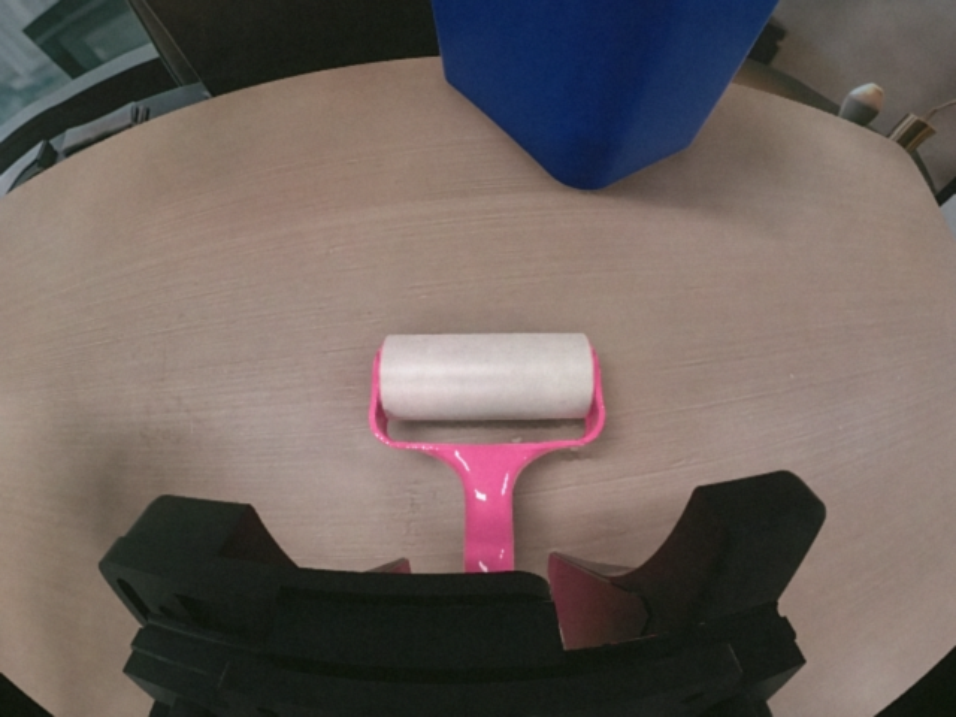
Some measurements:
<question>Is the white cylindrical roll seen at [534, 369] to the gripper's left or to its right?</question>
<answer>right</answer>
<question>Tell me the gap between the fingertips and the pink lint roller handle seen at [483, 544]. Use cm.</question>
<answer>1.7</answer>
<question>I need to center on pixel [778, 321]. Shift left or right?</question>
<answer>right</answer>
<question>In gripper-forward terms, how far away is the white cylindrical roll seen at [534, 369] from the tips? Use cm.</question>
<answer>6.5</answer>
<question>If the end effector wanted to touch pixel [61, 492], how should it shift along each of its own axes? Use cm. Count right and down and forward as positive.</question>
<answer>-32.6, 4.5, 5.0</answer>
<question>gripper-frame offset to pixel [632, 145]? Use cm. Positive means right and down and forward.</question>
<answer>10.2, -16.7, 15.6</answer>
